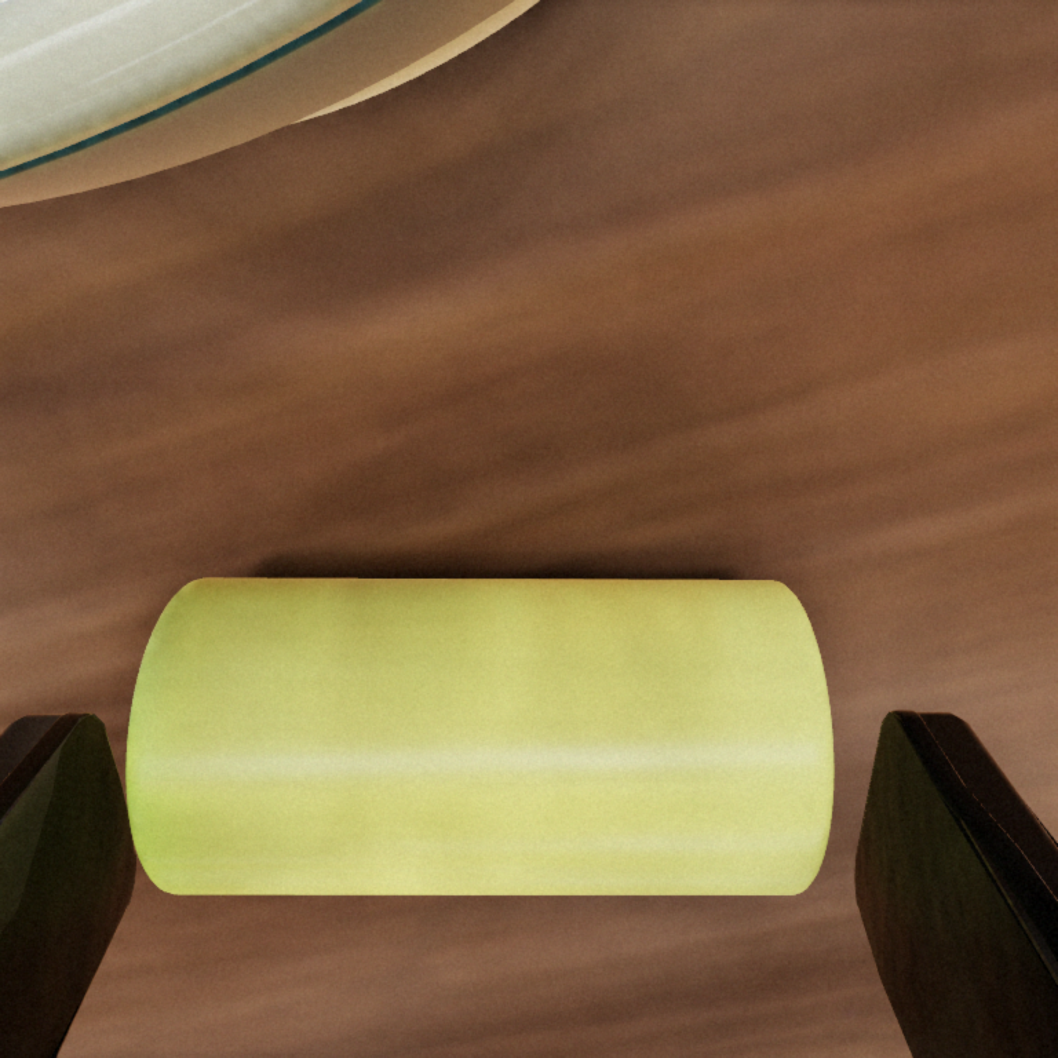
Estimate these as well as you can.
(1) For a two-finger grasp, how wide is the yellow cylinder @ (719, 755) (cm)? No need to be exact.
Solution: 3
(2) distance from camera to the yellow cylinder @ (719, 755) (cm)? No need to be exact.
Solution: 7
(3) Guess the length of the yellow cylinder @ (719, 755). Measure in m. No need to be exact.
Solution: 0.06
